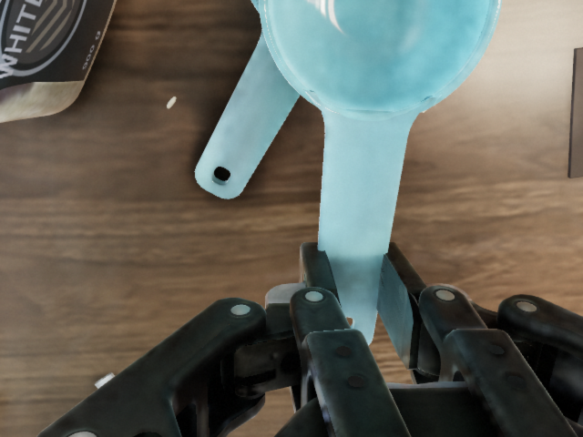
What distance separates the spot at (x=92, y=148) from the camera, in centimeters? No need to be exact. ~22 cm
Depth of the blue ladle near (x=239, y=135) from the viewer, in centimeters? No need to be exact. ~20 cm
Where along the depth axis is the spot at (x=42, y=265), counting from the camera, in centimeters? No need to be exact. ~23 cm
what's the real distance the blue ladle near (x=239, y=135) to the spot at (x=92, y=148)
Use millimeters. ~66 mm
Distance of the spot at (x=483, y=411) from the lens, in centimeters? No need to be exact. ~9 cm
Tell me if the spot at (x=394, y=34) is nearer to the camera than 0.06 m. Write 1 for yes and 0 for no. 0
